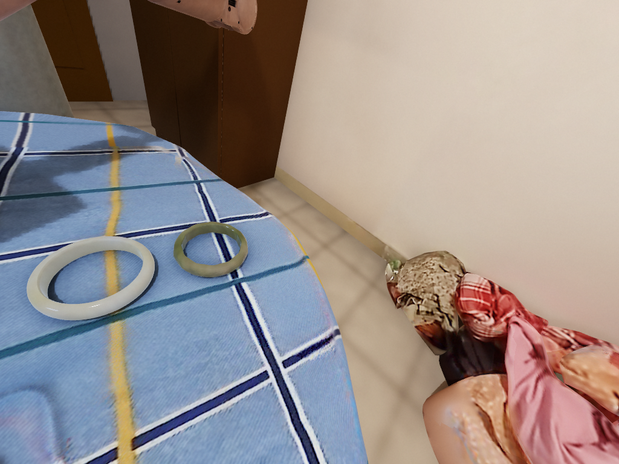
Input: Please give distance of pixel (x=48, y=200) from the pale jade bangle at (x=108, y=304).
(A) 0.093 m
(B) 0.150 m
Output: B
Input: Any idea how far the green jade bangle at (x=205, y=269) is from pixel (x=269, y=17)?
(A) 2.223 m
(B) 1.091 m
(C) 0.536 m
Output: B
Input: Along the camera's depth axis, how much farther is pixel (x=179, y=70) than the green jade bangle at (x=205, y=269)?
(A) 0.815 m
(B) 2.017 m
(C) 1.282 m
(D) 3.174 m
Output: A
